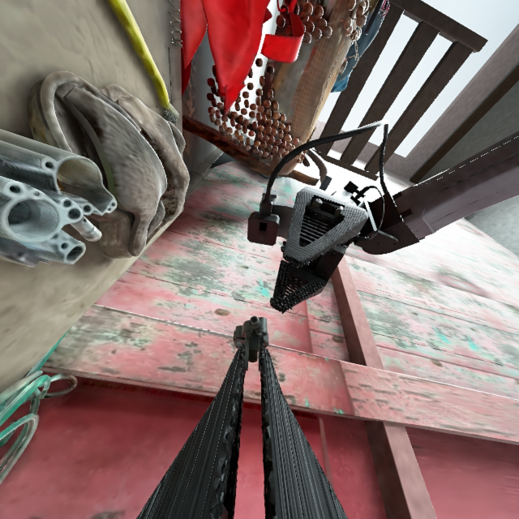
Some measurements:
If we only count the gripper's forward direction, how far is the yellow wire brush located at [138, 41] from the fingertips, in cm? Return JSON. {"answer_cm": 17.3}
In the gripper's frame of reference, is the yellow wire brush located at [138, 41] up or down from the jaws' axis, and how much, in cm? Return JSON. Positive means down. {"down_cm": -21.7}
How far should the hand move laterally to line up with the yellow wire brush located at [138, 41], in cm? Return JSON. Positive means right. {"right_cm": -11.3}
